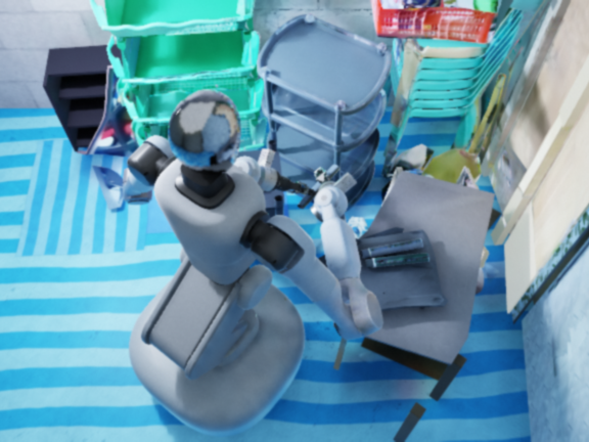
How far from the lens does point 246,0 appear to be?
2.102 metres

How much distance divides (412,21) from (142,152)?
1.092 meters

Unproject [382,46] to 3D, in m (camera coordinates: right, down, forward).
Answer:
(0.304, -0.600, 2.170)

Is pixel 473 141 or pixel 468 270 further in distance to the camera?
pixel 473 141

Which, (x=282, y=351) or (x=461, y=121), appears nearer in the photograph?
(x=282, y=351)

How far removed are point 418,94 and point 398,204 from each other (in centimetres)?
45.2

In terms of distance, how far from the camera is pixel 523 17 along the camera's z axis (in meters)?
2.076

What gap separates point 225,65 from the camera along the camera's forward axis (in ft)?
7.958

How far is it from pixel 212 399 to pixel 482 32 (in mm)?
1536

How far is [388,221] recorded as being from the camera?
2.214 meters

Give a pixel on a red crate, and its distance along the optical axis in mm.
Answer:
(435,27), 2177 mm

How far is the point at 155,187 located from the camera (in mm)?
1524

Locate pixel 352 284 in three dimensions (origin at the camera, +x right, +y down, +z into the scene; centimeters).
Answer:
(15.6, 17.3, 170.0)

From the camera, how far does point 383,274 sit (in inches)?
80.53

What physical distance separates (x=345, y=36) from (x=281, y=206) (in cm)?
64.5

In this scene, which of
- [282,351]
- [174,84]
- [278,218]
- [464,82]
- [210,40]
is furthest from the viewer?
[174,84]

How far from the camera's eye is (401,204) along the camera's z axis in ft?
7.388

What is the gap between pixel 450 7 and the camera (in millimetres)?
2117
